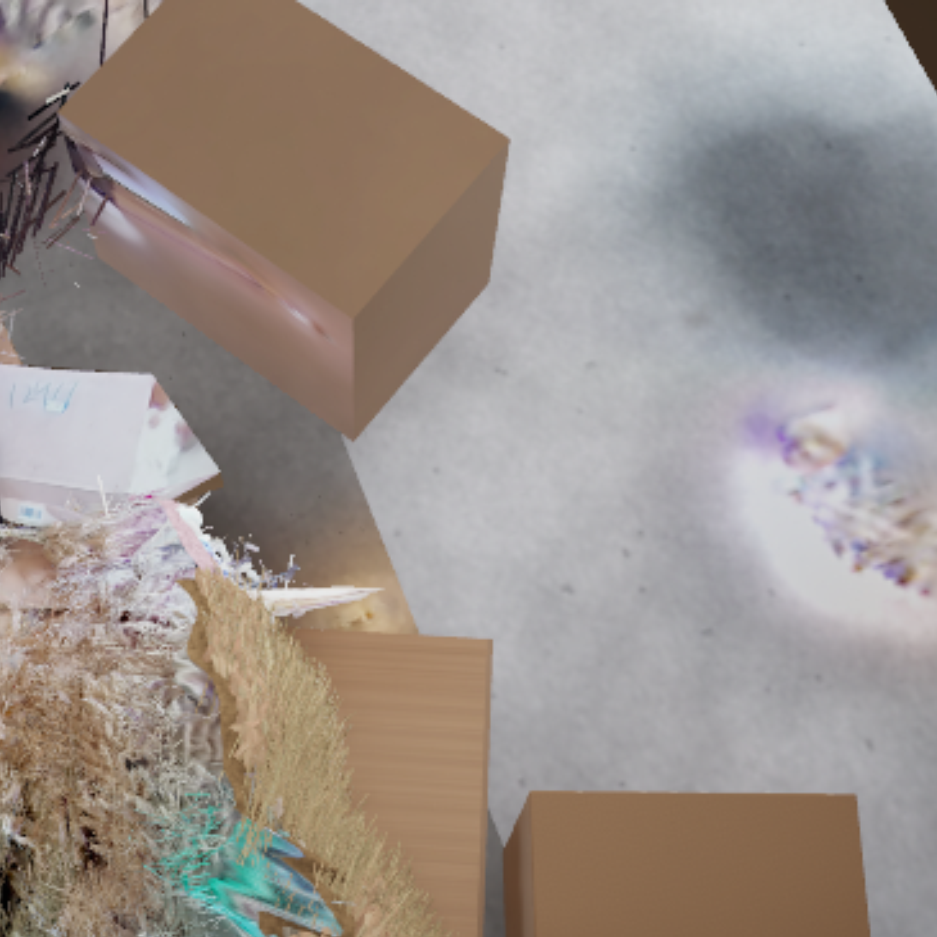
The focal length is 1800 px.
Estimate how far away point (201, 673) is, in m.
3.04
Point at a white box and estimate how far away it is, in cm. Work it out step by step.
Location: (39, 437)
Opposite edges: (75, 502), (84, 370)
Size in pixels = sqrt((84 - 75)^2 + (502 - 370)^2) = 132 px
True size: about 26.4 cm
Depth = focal length * true size / size in pixels = 1800 * 26.4 / 132 = 360.0 cm
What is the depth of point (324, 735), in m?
3.05
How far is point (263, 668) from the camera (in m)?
3.07
